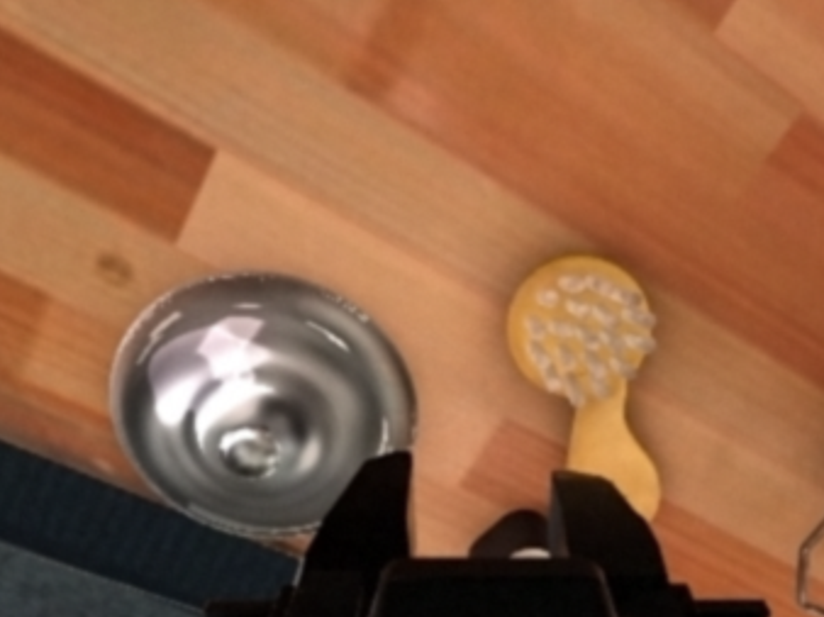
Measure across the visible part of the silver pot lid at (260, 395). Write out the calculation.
True span: about 8.4 cm
Endpoints: (151, 486), (363, 311)
Span in the image = sqrt((363 - 151)^2 + (486 - 311)^2) = 275 px
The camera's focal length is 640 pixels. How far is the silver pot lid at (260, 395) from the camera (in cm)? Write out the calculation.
Distance = focal length * true span / span in the image = 640 * 8.4 / 275 = 19.5 cm
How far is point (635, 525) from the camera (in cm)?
11.9
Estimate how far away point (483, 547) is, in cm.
21.1
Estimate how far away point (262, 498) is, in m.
0.19
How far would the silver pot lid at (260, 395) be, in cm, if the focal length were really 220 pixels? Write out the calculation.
Distance = focal length * true span / span in the image = 220 * 8.4 / 275 = 6.7 cm
